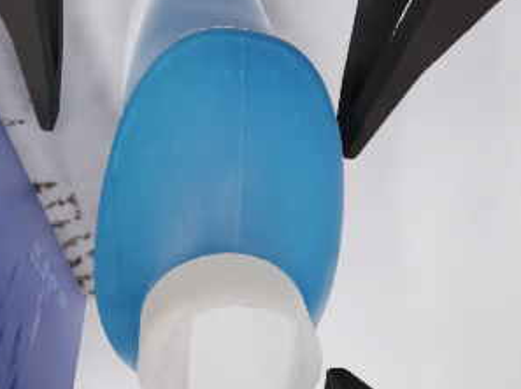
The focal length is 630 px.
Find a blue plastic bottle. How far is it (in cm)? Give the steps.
Position in the image: (269, 156)
Opposite edges: (108, 157), (343, 183)
Size in pixels = √((343 − 108)² + (183 − 157)²) = 236 px
Actual size ≈ 4.7 cm
Depth = focal length × actual size / size in pixels = 630 × 4.7 / 236 = 12.5 cm
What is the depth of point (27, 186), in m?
0.291
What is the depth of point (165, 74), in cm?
12.3
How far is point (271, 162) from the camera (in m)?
0.116
